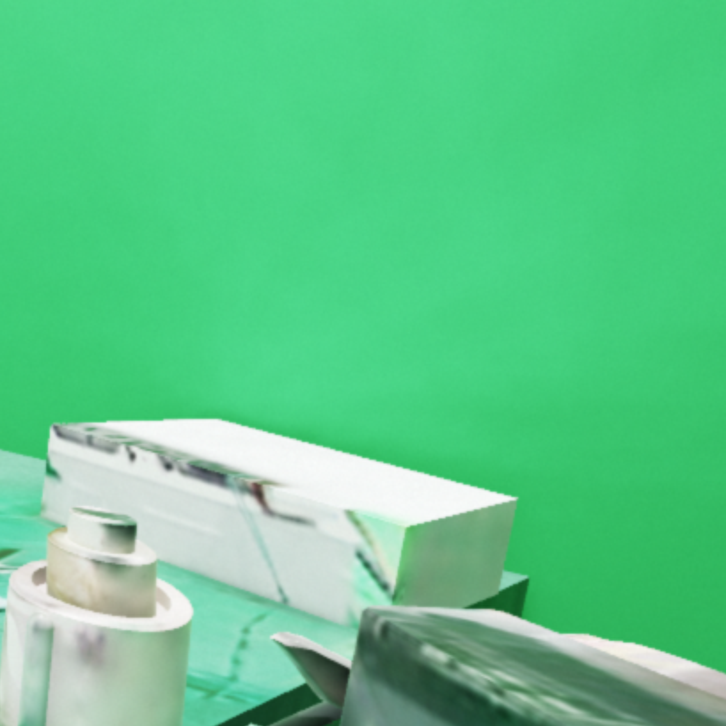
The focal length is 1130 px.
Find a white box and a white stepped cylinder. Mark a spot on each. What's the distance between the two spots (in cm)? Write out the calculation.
White box: pixel (236, 492), depth ≈ 61.7 cm
White stepped cylinder: pixel (86, 687), depth ≈ 38.4 cm
Gap across the image ≈ 8.2 cm
Depth gap = 61.7 - 38.4 = 23.3 cm
Straight-line distance = √(gap across the image² + depth gap²) = √(8.2² + 23.3²) = 24.7 cm
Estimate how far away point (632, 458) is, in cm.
71.0
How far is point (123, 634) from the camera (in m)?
0.382
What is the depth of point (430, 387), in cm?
75.4
